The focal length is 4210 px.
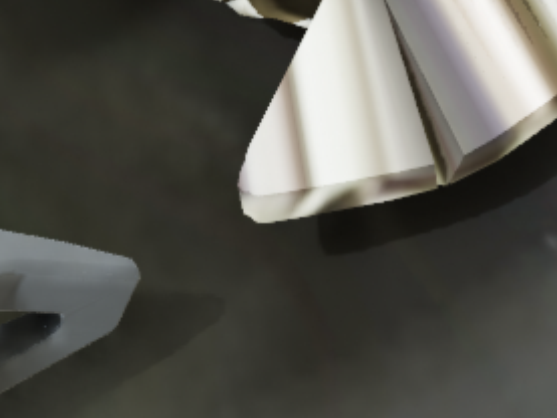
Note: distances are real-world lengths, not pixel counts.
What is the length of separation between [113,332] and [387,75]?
0.07 m

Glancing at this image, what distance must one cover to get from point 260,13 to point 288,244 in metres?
0.04

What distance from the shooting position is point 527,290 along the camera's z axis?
0.72 m

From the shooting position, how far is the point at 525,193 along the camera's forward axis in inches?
28.85

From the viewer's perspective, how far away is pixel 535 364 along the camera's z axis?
0.71 m

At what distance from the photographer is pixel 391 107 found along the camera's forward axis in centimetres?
70.0

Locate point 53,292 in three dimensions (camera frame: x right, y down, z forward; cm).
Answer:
(-3.6, 1.3, 66.6)

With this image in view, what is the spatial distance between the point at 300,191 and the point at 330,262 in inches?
1.54

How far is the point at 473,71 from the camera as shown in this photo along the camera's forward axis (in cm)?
70.6

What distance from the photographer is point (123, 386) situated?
71.0 cm

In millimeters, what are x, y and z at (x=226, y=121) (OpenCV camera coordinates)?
(-9, -15, 744)

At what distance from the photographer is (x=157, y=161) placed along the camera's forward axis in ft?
2.42

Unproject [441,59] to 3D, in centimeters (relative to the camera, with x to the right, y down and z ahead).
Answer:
(2.7, -2.5, 70.5)

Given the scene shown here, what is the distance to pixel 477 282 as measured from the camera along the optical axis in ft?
2.37

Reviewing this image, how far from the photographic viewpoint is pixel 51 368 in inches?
28.08
